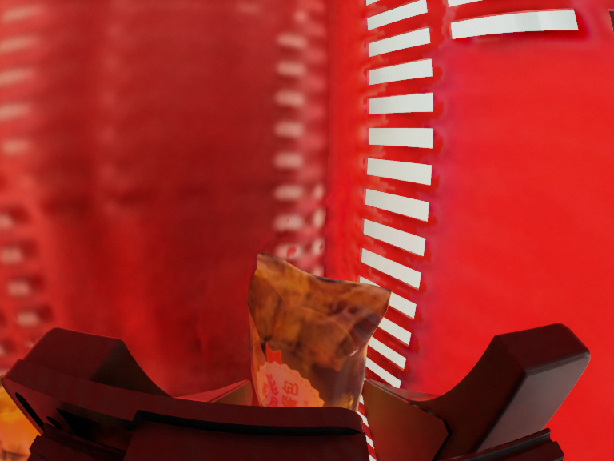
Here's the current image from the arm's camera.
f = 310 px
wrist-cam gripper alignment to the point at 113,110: 0.078 m to the left and 0.133 m up
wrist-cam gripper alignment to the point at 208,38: 0.043 m to the left and 0.162 m up
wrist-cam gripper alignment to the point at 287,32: 0.009 m to the left and 0.167 m up
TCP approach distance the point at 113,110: 0.011 m
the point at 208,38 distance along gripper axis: 0.034 m
